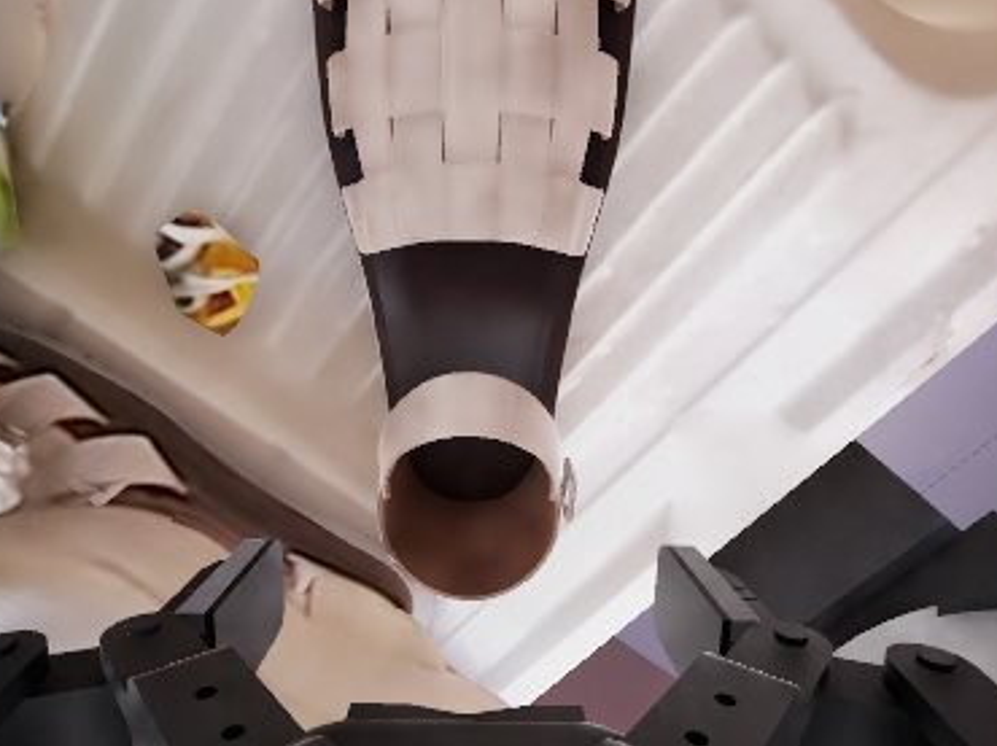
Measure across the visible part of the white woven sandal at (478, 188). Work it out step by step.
Physical size: about 9.0 cm
Opposite edges: (336, 188), (608, 188)
Size in pixels = 608 - 336 = 272 px
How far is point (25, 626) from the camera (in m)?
0.179
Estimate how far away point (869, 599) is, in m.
0.295
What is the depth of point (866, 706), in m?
0.091
